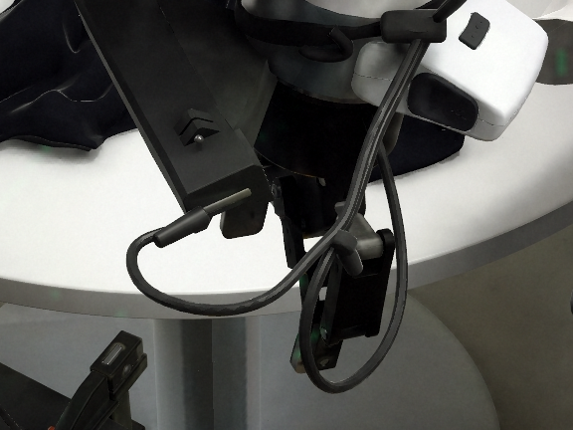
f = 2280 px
Point (379, 188) is at a depth of 5.1 feet.
Of point (442, 224) and point (208, 77), the lower depth value goes to point (208, 77).
The estimated distance from point (442, 224) to point (379, 188) is 0.2 feet.
